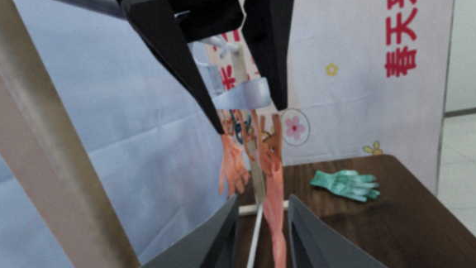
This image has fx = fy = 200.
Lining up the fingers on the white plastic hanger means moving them 0.2 cm to the left and 5.4 cm up.
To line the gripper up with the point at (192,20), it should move 5.0 cm to the left and 9.8 cm up.
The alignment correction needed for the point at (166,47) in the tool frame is 4.9 cm to the left and 8.1 cm up.
